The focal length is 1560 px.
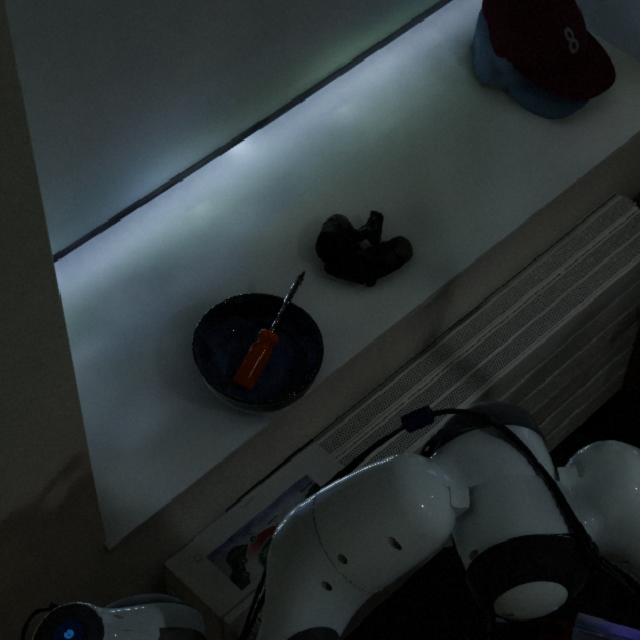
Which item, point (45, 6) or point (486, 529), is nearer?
point (486, 529)

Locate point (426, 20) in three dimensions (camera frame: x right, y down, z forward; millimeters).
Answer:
(184, -519, 2700)

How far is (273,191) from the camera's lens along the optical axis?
2.451 m

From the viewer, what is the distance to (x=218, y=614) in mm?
2186

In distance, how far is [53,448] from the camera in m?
1.827

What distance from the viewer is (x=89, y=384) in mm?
2220

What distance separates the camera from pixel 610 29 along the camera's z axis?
8.694ft

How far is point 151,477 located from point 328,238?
18.30 inches

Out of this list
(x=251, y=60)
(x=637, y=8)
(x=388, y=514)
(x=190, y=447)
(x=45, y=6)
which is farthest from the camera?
(x=637, y=8)

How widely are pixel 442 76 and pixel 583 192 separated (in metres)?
0.305

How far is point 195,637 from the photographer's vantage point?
61.86 inches

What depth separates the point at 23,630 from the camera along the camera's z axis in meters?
1.738

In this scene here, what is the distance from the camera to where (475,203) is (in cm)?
244.2

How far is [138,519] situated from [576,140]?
97.1 cm

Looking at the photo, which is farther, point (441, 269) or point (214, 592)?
point (441, 269)

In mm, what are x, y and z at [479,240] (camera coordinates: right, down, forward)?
(245, -122, 2396)

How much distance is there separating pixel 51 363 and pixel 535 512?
0.590 metres

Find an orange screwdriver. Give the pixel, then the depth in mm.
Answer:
(249, 376), 2182 mm
